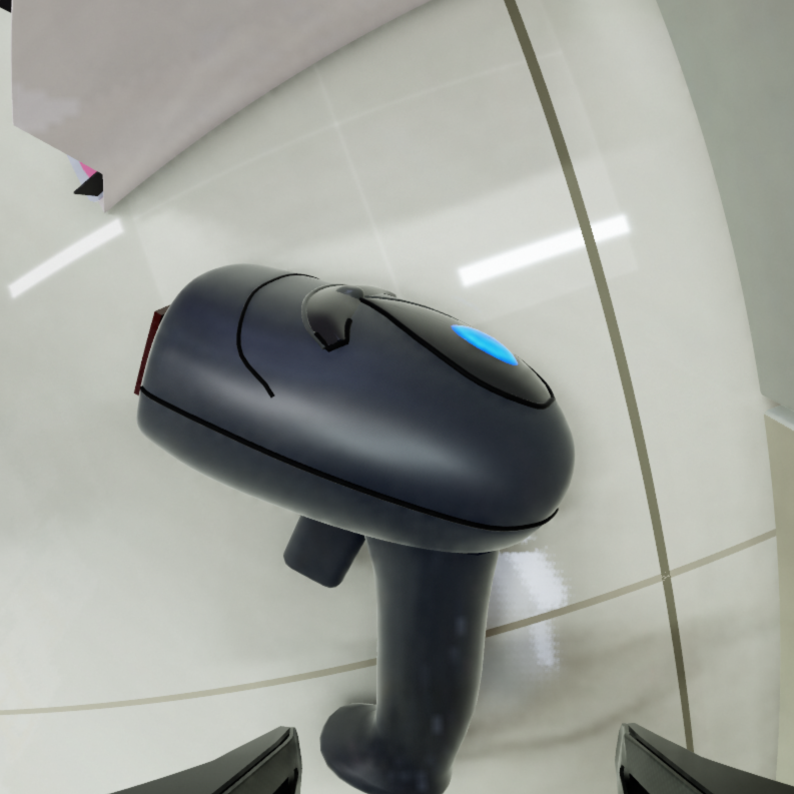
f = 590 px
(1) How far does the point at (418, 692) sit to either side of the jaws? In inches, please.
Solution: Left by 0.5 inches.
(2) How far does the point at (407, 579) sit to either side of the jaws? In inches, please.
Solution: Left by 0.5 inches.
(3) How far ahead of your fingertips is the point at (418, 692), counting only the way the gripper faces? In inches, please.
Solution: 0.8 inches.
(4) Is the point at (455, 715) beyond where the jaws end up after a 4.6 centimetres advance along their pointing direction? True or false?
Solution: False.
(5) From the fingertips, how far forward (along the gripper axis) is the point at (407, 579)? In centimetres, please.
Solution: 0.8 centimetres.
